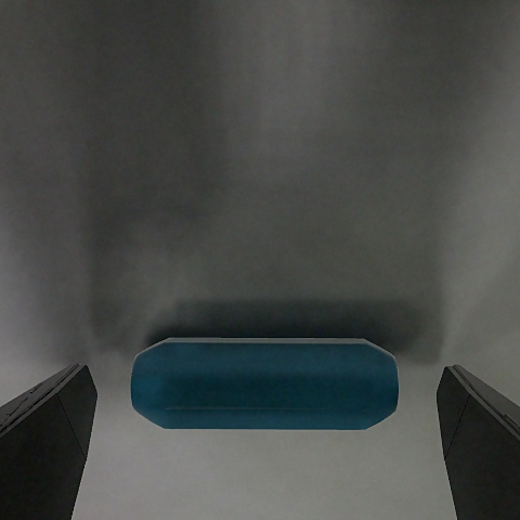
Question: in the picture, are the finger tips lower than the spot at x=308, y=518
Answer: No.

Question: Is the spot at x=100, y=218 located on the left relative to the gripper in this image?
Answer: yes

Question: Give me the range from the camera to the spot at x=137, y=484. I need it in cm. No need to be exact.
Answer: It's 20 centimetres away.

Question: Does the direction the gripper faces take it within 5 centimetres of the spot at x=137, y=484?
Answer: no

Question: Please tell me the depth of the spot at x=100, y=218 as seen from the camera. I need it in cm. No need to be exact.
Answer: That's 12 centimetres.

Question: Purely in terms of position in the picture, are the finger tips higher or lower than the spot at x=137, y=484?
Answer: The finger tips are higher in the picture.

